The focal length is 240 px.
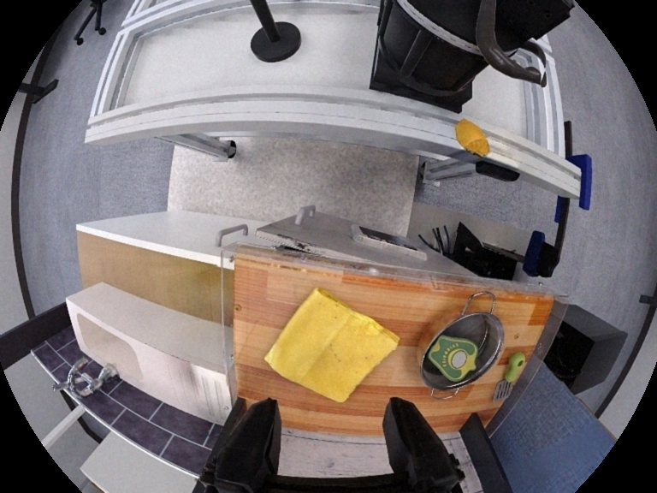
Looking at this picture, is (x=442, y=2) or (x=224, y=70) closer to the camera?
(x=442, y=2)

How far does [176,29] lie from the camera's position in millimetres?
200

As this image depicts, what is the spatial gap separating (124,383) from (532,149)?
2.148 feet

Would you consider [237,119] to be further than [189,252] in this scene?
No

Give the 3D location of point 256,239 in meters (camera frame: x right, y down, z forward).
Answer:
(-0.140, -0.014, 0.451)

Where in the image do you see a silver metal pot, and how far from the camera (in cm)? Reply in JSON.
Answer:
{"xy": [486, 334], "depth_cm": 22.4}

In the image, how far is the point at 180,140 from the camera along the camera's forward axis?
40.2cm

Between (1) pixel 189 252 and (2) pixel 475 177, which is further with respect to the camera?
(2) pixel 475 177

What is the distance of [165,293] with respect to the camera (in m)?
0.32

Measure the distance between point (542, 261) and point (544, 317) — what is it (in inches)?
3.47

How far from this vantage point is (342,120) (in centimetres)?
19.1

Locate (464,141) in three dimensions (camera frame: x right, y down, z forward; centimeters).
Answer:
(12.6, -9.7, 18.4)

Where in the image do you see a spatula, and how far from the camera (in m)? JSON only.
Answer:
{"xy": [517, 361], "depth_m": 0.216}

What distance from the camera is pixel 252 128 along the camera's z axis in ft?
0.72

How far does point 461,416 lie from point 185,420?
0.40 meters

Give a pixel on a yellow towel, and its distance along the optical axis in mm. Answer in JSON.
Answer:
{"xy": [334, 330], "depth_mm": 224}

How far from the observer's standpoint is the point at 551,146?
7.03 inches

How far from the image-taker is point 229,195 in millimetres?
735

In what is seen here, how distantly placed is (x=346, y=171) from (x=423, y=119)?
0.53 metres

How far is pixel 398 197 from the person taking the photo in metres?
0.71
